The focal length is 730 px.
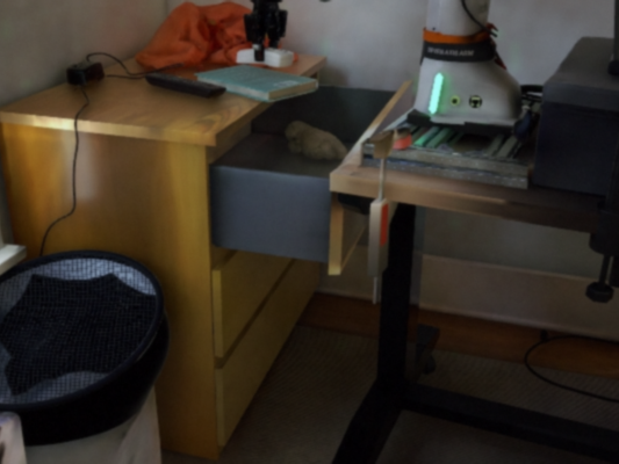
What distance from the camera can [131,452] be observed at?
136.2 centimetres

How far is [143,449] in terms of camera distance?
139.4 centimetres

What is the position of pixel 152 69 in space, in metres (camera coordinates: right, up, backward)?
(-0.380, 0.395, -1.779)

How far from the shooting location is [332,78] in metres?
2.117

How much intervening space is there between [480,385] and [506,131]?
85.2 cm

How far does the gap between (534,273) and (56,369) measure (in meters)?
1.419

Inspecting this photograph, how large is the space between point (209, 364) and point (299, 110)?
2.741 feet

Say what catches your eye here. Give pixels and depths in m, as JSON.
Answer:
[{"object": "black remote control", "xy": [208, 88], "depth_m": 1.537}, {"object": "teal book", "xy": [229, 79], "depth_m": 1.628}, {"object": "hamper", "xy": [90, 429], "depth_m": 1.260}, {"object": "plush toy", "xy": [315, 147], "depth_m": 1.897}]

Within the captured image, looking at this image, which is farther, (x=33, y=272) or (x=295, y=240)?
(x=33, y=272)

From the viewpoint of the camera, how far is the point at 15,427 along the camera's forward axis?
1.183 m

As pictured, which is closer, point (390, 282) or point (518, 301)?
point (390, 282)

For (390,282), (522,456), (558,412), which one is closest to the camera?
(390,282)

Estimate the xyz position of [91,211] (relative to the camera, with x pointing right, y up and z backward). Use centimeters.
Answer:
(-43.8, 4.1, -147.5)

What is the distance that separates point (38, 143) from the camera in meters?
1.446

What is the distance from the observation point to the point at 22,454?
120.9 cm

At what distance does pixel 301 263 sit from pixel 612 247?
110.2 centimetres

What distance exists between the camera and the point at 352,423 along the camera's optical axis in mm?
1572

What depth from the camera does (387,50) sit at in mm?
2042
